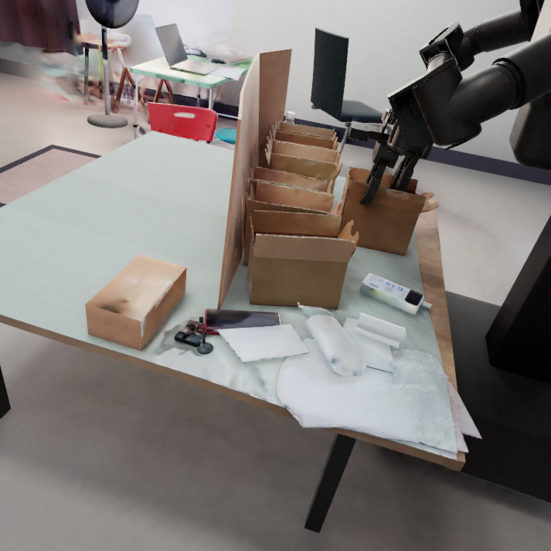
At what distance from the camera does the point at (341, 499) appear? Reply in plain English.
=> About 1.24 m from the camera.
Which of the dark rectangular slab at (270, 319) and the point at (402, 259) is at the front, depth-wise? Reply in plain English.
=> Should be the dark rectangular slab at (270, 319).
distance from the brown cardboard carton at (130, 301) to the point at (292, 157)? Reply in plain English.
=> It's about 0.70 m.
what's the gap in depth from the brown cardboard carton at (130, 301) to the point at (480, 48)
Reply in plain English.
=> The point at (480, 48) sits 0.44 m further back.
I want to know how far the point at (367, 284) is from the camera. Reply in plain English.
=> 1.12 m, roughly.
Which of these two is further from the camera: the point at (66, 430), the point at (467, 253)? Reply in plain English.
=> The point at (467, 253) is the more distant one.
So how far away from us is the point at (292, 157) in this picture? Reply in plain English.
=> Maybe 1.34 m.
